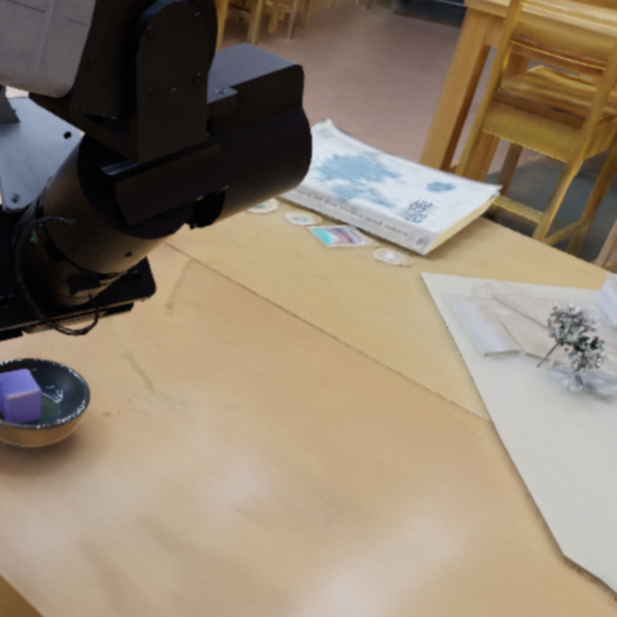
Tell me the distance between the white book located at [420, 192] and the dark round bowl located at [66, 402].
Answer: 0.650 meters.
Estimate the distance between the camera and the white book located at [420, 192].
Answer: 1.150 meters.
For this image, determine the depth of the dark round bowl located at [66, 402].
Answer: 0.637 meters.
distance from camera to the surface at [384, 222]?
Answer: 1.070 meters.
How far back from the lens is the surface at [10, 316]?
Answer: 0.414 meters.
what's the gap in depth from the surface at [23, 6] to the surface at [262, 168]
Answer: 0.132 meters.
